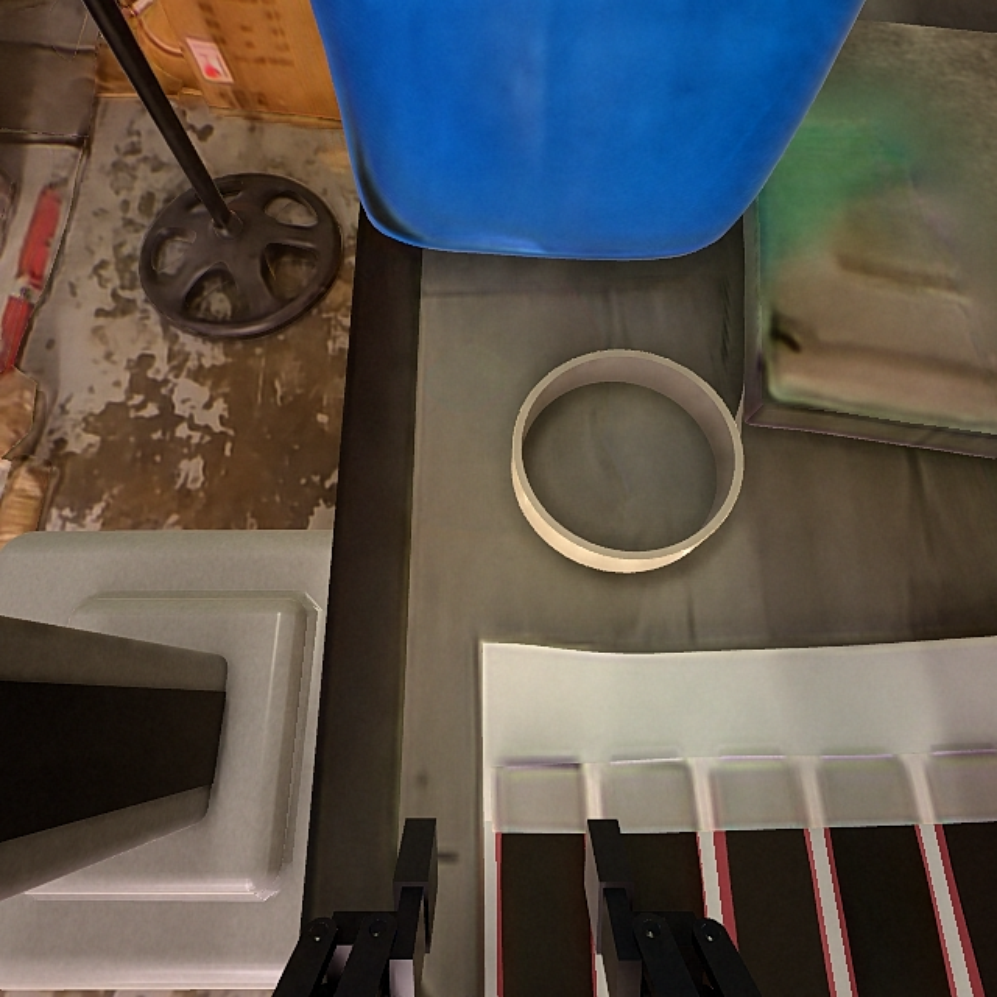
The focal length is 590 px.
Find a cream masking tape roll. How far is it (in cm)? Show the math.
Location: (546, 391)
Edge pixels: (512, 461), (743, 461)
Size in pixels = 743 - 512 = 231 px
True size ≈ 8.3 cm
Distance from the camera = focal length * true size / size in pixels = 590 * 8.3 / 231 = 21.2 cm
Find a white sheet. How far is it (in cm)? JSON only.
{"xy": [577, 715], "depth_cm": 19.8}
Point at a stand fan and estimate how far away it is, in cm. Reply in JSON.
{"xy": [240, 236], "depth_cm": 120.0}
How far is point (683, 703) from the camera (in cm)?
20.0
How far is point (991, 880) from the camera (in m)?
0.181
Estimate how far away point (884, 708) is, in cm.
19.9
